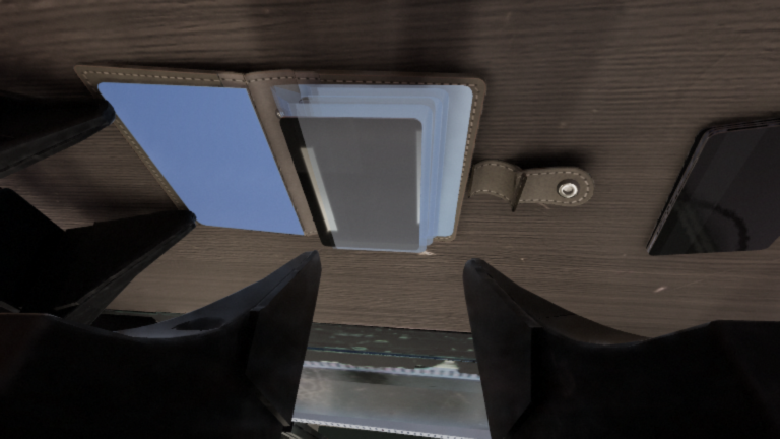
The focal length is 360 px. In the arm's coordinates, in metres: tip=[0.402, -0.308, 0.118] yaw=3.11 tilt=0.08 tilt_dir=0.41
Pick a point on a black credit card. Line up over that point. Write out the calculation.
Black credit card: at (746, 164)
Going straight down, the gripper lands at: (399, 196)
Offset right in the image ~ 0.140 m
Offset up in the image ~ 0.019 m
Image right, in the arm's axes = (cos(yaw), sin(yaw)) = (cos(3.11), sin(3.11)) = (-1.000, 0.032)
Image up, in the arm's axes = (-sin(yaw), cos(yaw)) = (-0.032, -1.000)
Move = offset right * image right + offset up * image up = 0.140 * (-1.000, 0.032) + 0.019 * (-0.032, -1.000) = (-0.141, -0.015) m
New position = tip + move = (0.402, -0.308) + (-0.141, -0.015) = (0.261, -0.323) m
Distance to move = sqrt((-0.141)**2 + (-0.015)**2) = 0.142 m
Already lined up (within 0.02 m)? 0.142 >= 0.02, so no
